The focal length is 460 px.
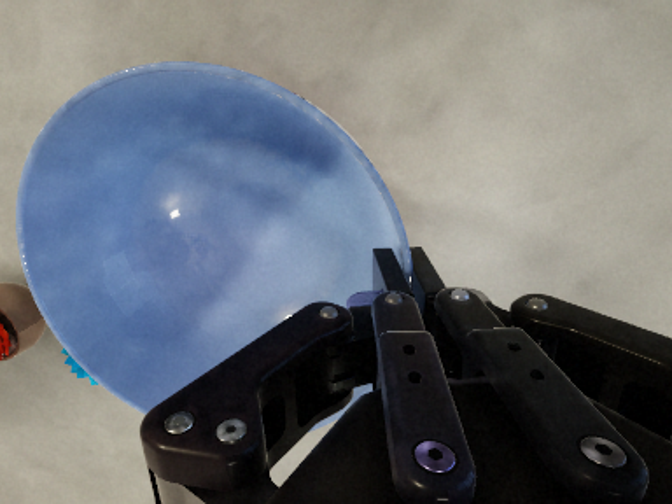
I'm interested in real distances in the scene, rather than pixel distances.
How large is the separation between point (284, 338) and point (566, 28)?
25.9cm

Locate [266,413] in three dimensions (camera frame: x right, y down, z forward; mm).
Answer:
(-17, 39, 109)

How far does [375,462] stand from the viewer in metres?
0.08

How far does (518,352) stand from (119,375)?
170 millimetres

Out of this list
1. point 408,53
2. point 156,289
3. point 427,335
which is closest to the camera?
point 427,335

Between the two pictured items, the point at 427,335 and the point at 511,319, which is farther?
the point at 511,319

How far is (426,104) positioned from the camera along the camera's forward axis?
0.29 m

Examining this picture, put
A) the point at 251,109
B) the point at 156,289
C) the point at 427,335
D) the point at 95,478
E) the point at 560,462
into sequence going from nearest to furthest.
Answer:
1. the point at 560,462
2. the point at 427,335
3. the point at 251,109
4. the point at 156,289
5. the point at 95,478

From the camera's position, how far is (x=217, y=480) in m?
0.08

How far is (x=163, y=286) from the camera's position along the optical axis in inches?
8.98

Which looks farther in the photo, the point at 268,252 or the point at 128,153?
the point at 268,252

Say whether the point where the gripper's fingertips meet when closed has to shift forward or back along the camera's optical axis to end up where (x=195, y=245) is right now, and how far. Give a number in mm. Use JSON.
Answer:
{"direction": "forward", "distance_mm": 61}

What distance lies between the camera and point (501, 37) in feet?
0.89

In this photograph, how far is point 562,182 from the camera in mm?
298

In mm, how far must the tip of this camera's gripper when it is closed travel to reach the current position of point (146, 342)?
126

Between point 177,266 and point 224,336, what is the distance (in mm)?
43

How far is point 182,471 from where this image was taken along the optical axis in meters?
0.08

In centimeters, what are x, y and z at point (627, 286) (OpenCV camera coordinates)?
(19.5, 2.3, 31.8)

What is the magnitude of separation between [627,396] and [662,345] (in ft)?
0.05

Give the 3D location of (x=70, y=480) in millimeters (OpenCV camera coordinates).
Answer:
(-278, 239, 463)

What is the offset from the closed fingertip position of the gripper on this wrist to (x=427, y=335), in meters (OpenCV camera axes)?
(-0.003, 0.011, -0.071)

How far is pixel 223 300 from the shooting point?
9.31 inches

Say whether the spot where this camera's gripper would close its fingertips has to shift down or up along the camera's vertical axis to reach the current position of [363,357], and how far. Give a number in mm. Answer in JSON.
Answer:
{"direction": "down", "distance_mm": 21}

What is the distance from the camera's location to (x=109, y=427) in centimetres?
42.8

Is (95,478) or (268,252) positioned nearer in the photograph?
(268,252)

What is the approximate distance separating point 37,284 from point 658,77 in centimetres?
33.6

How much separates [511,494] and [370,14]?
270mm
